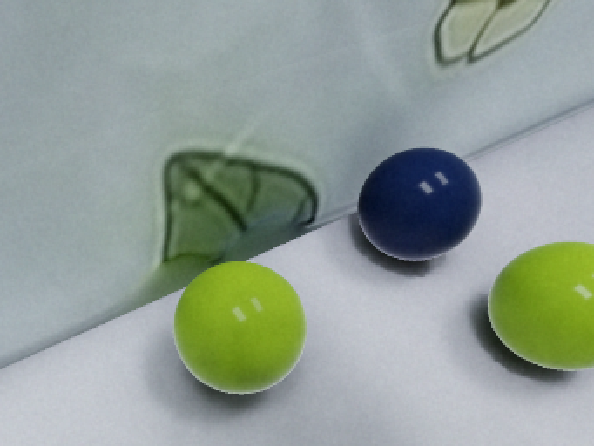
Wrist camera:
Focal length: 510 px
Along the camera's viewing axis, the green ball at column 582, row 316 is 13.8cm out.
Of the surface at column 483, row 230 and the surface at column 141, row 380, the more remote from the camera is the surface at column 483, row 230.
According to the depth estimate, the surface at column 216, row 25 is 11.0cm from the camera.
